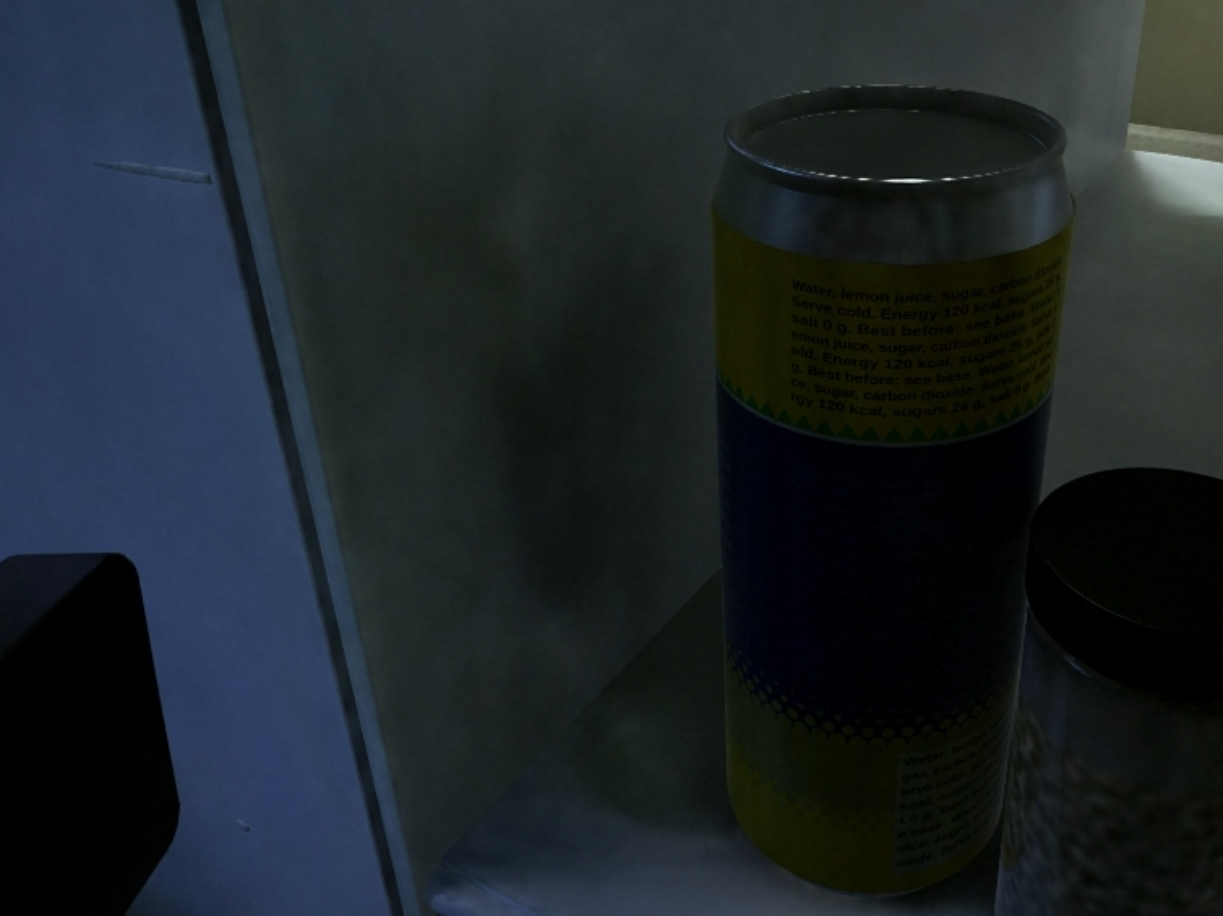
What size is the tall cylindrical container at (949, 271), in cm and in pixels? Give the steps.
True span ≈ 14.8 cm
Edges: (892, 84), (892, 896)
Span in the image = 896 − 84 = 812 px
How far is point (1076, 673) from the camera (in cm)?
17.2
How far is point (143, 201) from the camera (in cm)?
18.1
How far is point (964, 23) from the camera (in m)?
0.389
